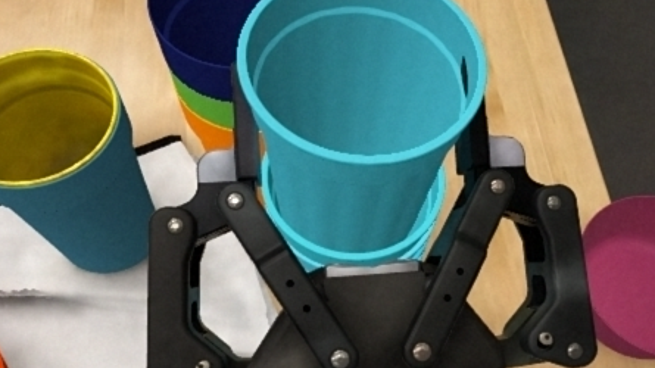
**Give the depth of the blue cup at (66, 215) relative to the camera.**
The blue cup at (66, 215) appears at a camera distance of 36.3 centimetres.

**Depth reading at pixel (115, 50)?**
From the lens, pixel (115, 50) is about 56.7 centimetres away.

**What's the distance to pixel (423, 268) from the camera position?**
Seen from the camera, pixel (423, 268) lies at a depth of 20.1 centimetres.

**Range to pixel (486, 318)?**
The camera sees pixel (486, 318) at a depth of 44.9 centimetres.

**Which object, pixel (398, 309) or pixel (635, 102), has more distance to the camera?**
Comparing pixel (635, 102) and pixel (398, 309), the more distant object is pixel (635, 102).

